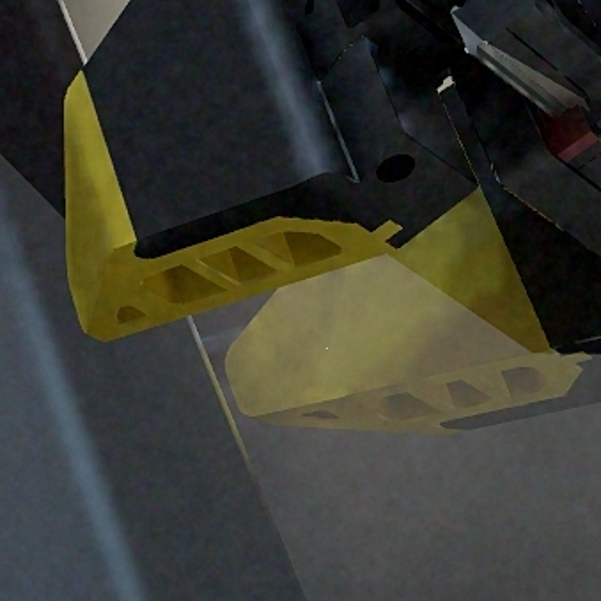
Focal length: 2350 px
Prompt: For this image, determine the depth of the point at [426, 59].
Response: 34.8 cm

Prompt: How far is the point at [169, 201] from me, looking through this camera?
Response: 34.6 cm

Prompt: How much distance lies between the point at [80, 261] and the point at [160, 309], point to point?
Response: 1.6 cm

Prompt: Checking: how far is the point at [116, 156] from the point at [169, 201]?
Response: 1.6 cm

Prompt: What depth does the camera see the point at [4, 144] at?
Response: 43.7 cm

